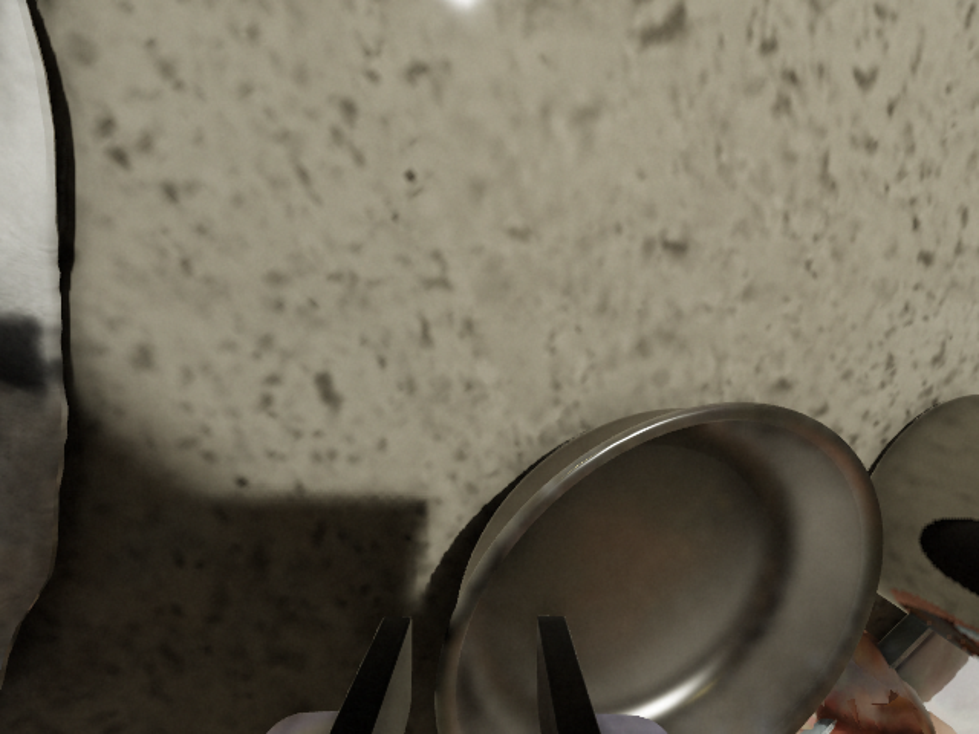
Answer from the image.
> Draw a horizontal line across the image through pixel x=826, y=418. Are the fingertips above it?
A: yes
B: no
B
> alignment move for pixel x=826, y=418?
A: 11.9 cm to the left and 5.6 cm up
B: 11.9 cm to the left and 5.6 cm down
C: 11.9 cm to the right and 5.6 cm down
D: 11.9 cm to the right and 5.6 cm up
D
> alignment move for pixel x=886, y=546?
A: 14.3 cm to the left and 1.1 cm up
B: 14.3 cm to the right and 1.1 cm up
B
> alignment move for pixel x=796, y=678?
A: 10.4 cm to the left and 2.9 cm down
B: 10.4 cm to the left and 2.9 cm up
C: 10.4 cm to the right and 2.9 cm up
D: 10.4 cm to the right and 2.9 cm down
D
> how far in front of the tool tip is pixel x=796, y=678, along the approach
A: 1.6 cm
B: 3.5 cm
B
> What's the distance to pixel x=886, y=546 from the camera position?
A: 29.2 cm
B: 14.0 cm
B
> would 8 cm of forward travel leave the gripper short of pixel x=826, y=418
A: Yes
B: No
B
